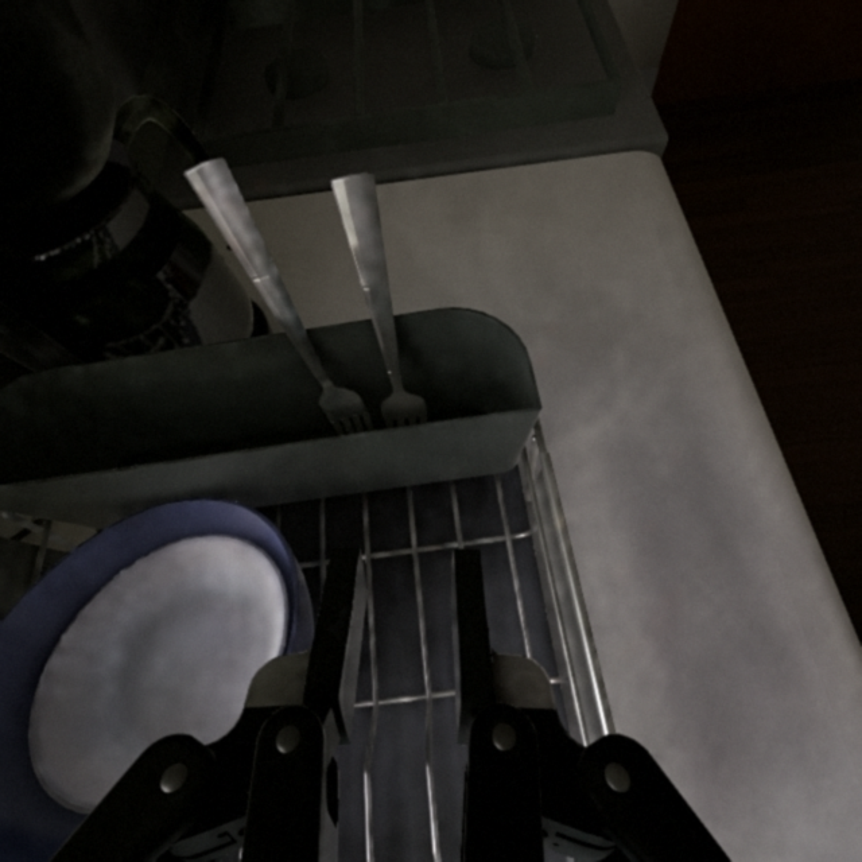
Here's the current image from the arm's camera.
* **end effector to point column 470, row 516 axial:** 15.6 centimeters
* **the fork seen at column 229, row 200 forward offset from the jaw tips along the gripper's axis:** 15.6 centimeters
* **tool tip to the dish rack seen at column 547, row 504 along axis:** 11.2 centimeters
